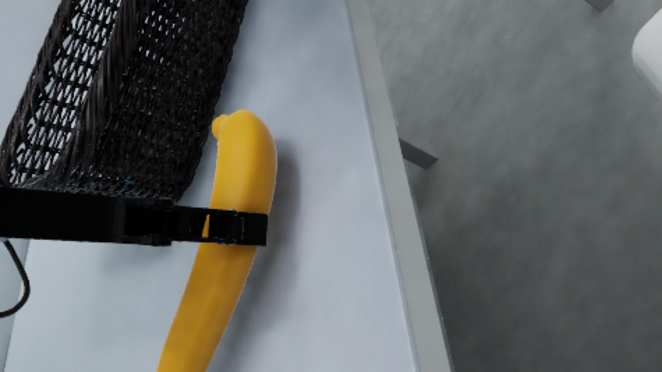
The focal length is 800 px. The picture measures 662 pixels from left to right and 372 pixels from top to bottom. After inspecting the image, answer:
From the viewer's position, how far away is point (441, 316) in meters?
1.472

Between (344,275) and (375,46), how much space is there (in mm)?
176

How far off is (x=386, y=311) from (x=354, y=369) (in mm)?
32

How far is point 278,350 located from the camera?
44.0 centimetres

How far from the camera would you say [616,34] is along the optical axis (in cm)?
138.1

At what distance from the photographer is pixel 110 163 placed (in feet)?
1.937

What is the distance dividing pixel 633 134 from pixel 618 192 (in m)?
0.101

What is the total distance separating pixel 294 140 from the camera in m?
0.519

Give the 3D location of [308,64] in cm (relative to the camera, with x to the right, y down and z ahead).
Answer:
(-1.5, -8.1, 54.4)

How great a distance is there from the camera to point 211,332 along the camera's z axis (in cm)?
45.5

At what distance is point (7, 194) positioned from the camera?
38.2 cm

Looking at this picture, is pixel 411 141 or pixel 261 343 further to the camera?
pixel 411 141

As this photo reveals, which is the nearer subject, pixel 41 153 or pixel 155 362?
pixel 155 362

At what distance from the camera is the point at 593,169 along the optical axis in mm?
1309

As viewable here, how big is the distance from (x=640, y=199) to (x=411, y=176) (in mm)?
597

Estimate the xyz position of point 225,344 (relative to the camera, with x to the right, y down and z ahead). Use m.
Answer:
(-0.065, 0.097, 0.493)

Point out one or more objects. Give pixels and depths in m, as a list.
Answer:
- yellow banana (190, 329): 0.454 m
- dark brown basket (186, 89): 0.636 m

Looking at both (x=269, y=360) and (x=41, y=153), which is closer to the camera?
(x=269, y=360)
